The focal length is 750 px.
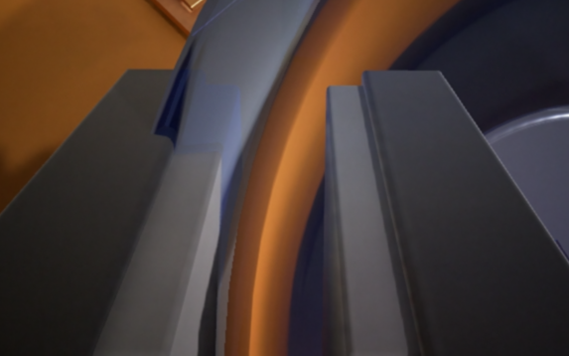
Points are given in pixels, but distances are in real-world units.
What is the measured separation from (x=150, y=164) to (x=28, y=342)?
0.017 m

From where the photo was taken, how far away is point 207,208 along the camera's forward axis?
4.2 cm

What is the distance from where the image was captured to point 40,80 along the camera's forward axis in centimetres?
12.1

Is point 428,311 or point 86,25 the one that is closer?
point 428,311

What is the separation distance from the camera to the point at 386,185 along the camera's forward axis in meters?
0.044

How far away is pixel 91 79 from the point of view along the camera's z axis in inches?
4.81

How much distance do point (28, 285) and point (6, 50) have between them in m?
0.097

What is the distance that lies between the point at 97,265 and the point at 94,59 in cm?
9.4

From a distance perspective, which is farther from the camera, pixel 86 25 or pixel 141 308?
pixel 86 25

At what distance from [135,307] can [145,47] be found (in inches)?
3.81

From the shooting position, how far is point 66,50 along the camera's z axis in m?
0.123

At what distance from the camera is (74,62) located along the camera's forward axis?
0.122m

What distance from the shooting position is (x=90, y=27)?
12.4cm

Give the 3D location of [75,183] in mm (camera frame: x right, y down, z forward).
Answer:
(-12, 0, 43)

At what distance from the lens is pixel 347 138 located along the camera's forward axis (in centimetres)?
5.1

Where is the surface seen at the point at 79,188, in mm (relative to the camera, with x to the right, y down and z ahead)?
(-11, 1, 42)

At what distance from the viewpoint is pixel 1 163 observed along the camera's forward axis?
4.60 inches

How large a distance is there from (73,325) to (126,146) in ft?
0.061

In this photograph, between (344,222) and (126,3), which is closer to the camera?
(344,222)

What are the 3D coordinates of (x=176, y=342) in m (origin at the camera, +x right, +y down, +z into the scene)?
(-0.005, 0.007, 0.032)

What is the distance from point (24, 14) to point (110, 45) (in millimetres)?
15
